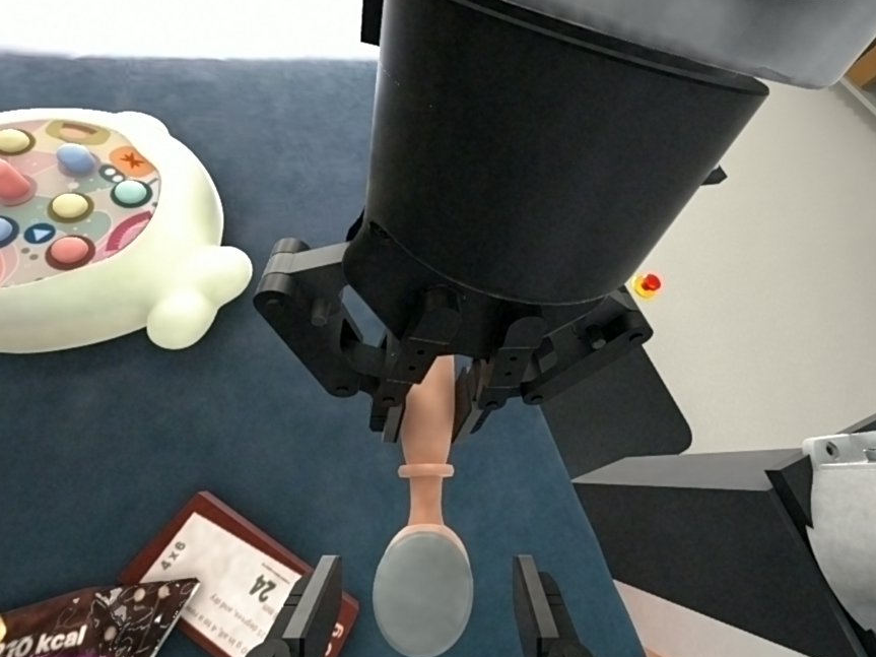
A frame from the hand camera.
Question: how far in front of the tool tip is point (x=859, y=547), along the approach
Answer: roughly 15.7 cm

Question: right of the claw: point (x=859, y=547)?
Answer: yep

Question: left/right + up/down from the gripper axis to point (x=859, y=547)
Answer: right 33.9 cm, down 9.2 cm

